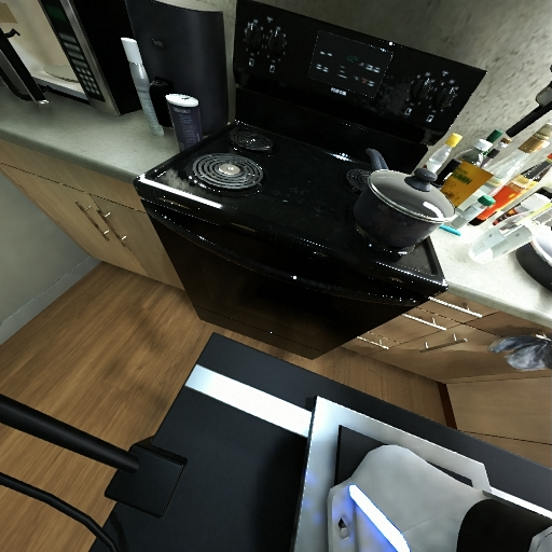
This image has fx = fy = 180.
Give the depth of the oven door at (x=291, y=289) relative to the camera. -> 55.3 cm
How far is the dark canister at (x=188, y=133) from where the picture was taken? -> 55.7 cm
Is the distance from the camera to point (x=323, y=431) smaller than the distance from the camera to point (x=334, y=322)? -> yes
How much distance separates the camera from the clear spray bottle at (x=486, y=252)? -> 51.4 cm
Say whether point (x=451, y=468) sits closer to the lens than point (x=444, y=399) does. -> yes
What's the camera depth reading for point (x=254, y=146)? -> 60.6 cm
